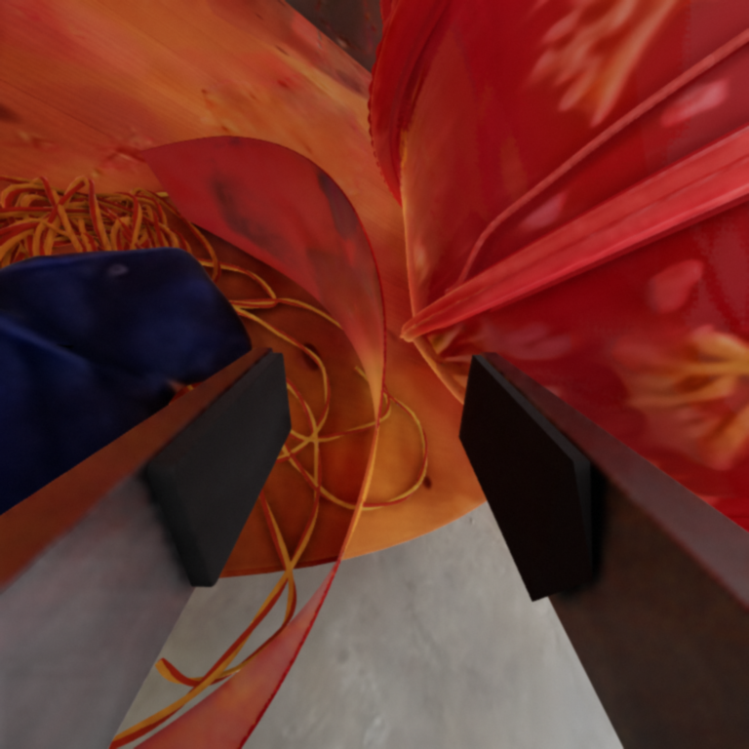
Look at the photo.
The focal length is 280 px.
Q: lateral offset of the tangled red yellow string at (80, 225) from the gripper fingers?
A: It comes to 17.7 cm to the left.
Q: left shift needed to align gripper with the thin curved red strip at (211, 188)? Return a boolean.
A: True
Q: From fingertips to the surface at (498, 233), what's the distance?
A: I'd put it at 9.9 cm.
Q: Shift needed to aim at the surface at (713, 119), excluding any forward motion?
A: Go 9.7 cm to the right and 6.9 cm up.
Q: To aim at the surface at (611, 410), where should the TCP go, across and up or down?
A: Move the gripper 10.4 cm to the right and 3.0 cm down.
